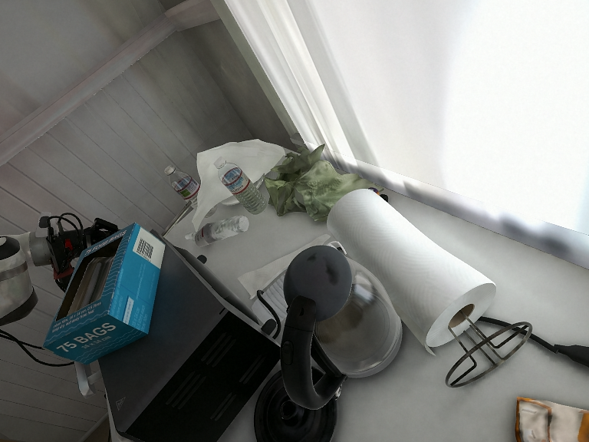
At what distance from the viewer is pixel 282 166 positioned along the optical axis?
0.902 m

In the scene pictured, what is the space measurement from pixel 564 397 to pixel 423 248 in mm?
235

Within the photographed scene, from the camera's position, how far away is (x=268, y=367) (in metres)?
0.547

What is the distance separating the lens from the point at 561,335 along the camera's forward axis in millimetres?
419

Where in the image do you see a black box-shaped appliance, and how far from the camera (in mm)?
(221, 351), 468 mm

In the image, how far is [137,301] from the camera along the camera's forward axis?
50.2cm

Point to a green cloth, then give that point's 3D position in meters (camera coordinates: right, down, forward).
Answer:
(320, 203), at (0.062, -0.042, 0.768)

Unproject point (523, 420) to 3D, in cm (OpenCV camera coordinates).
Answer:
(26.7, 23.2, 37.0)

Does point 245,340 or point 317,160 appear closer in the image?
point 245,340

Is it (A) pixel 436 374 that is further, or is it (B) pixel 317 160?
(B) pixel 317 160

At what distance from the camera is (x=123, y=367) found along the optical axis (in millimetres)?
468

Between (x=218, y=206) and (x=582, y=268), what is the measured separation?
0.885 m

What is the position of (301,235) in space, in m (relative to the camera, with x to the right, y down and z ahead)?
(0.016, 0.036, 0.769)

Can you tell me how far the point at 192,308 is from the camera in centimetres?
48.0

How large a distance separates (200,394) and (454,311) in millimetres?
377

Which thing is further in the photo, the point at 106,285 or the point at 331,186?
the point at 331,186

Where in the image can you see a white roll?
(413, 291)

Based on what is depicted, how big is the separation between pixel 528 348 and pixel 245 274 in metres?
0.556

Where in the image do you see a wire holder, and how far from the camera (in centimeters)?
[526,336], 40.0 centimeters

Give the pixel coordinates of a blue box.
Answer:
(100, 289)

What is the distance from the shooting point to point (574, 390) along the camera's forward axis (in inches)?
14.99

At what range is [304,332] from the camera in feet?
1.271
